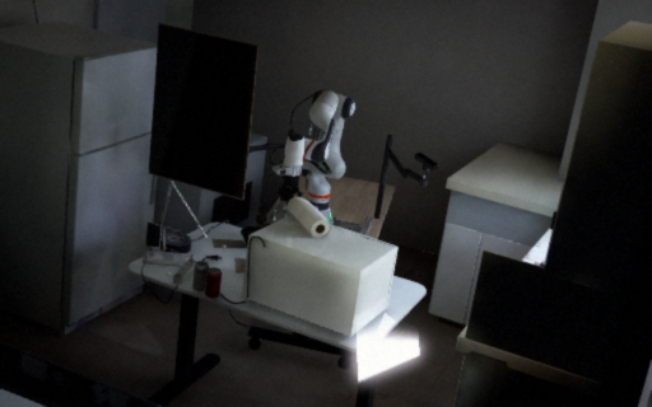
Which one is less deep in the scene, the white power strip at column 181, row 277 or the spot at pixel column 141, row 167?
A. the white power strip at column 181, row 277 B. the spot at pixel column 141, row 167
-> A
Going by depth from the camera, is the spot at pixel column 74, row 277 the nearer one relative to the white tissue roll at column 311, row 218?
A. No B. Yes
-> A
Can you tell how far the white microwave at column 299, row 282 is from the camera?
A. 385cm B. 729cm
-> A
Report the point-to-point distance between the red soda can at column 210, row 279 and the spot at pixel column 651, row 134.
A. 106cm B. 189cm
-> B
Tell me how far into the scene the red soda can at column 210, row 279 sits, measured from the camera.
A. 584cm B. 396cm
-> B
Tell me the distance from the camera to the spot at pixel column 586, row 249.
A. 209cm B. 323cm C. 768cm D. 498cm
-> B
camera to the spot at pixel column 651, row 134 distance pls
A. 304cm B. 525cm C. 176cm
-> A
How far into the scene is the spot at pixel column 74, row 382, counting from the camera?
A. 237cm B. 67cm C. 126cm D. 446cm
-> D
